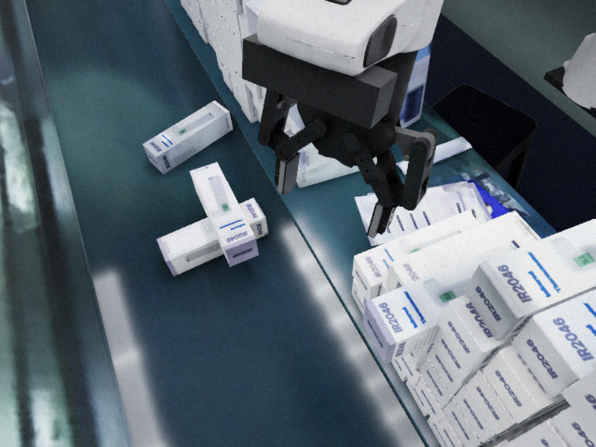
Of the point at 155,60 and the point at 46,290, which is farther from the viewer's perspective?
the point at 155,60

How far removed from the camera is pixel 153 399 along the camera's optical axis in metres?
0.634

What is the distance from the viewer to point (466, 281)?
1.453ft

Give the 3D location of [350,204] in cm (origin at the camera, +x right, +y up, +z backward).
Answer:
(9.2, 3.3, -80.2)

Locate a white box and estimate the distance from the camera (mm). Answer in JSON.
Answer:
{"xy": [209, 194], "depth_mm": 716}

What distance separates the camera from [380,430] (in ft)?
1.961

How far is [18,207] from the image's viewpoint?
0.834 m

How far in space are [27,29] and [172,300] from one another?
0.904 metres

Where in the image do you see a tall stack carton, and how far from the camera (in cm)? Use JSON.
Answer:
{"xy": [451, 440], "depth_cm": 51.2}

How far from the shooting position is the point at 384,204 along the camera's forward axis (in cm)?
36.4

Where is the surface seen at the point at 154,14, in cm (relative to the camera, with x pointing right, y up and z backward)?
(-37.7, 54.7, -120.3)

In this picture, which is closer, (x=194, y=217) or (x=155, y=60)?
(x=194, y=217)

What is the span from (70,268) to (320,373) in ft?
1.438

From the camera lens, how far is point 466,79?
83.76 inches

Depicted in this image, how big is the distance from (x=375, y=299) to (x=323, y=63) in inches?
10.12

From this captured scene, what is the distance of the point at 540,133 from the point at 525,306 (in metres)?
1.845

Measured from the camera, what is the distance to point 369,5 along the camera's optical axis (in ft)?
0.802

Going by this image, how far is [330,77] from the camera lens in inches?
10.05

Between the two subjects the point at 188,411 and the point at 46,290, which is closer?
the point at 188,411
